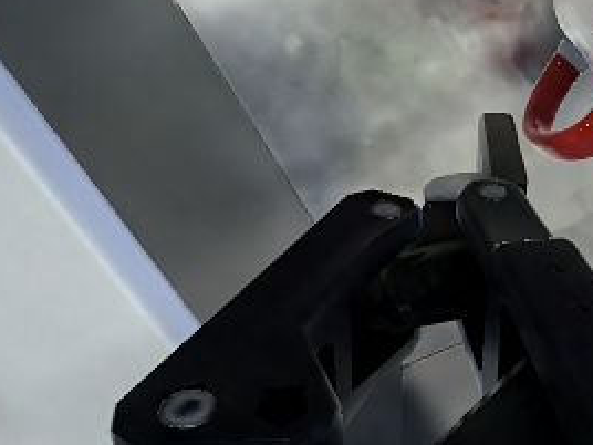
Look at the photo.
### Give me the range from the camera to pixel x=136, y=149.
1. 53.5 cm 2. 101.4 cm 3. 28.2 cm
3.

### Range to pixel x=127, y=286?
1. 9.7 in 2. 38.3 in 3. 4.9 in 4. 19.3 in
1.

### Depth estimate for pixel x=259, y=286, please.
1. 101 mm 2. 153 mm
1.

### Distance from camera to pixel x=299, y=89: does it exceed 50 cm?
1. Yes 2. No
2.

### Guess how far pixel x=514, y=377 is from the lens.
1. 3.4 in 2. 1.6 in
1.

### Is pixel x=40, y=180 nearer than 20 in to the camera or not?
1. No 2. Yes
2.

